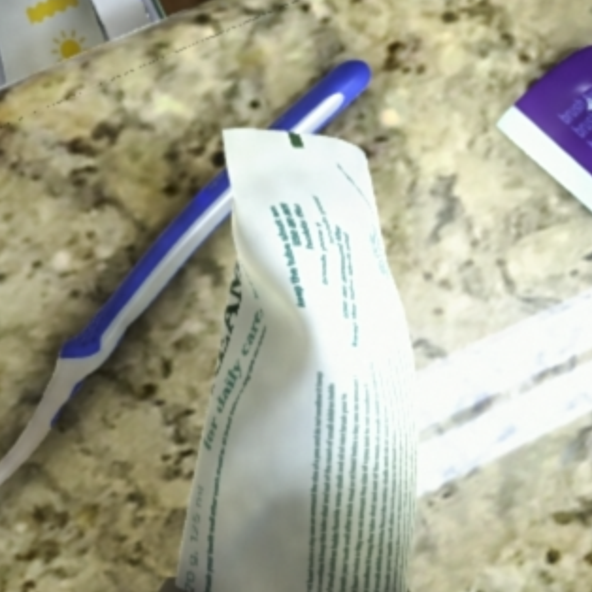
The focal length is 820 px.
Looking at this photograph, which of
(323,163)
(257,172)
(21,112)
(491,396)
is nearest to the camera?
(257,172)

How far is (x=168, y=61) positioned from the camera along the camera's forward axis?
224 mm

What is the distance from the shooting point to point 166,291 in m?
0.23

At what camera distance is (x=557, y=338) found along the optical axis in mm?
243

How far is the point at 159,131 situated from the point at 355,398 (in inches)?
4.73

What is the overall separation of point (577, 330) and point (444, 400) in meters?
0.04

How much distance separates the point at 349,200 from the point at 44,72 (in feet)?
0.40

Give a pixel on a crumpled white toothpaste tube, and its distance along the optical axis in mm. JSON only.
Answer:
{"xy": [291, 345], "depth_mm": 137}

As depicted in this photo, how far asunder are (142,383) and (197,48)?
0.307 ft

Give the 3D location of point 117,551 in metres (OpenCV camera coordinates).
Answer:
(-0.050, 0.072, 0.233)

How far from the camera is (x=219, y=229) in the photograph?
0.751 feet

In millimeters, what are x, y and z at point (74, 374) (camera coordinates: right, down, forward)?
(-58, 20, 216)

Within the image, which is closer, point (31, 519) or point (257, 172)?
point (257, 172)

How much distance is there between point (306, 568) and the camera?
14.6cm

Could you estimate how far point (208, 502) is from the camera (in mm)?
152

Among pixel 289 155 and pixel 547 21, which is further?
pixel 547 21

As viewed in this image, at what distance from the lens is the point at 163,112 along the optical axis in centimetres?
22.5

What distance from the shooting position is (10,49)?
320 mm
